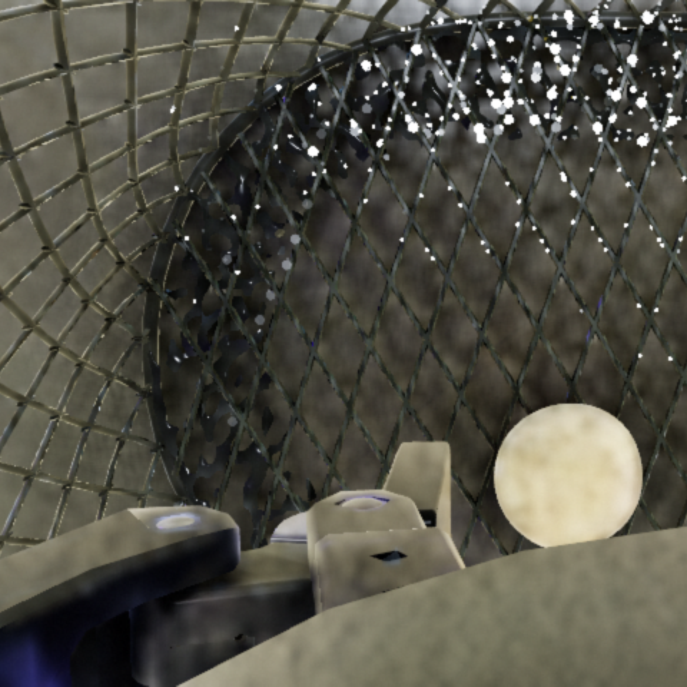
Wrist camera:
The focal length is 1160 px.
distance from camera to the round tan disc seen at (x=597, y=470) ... 18 centimetres
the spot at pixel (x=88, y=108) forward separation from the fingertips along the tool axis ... 3 centimetres
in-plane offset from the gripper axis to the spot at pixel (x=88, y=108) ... left: 8 centimetres and up: 6 centimetres
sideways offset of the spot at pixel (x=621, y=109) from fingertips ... right: 1 centimetre
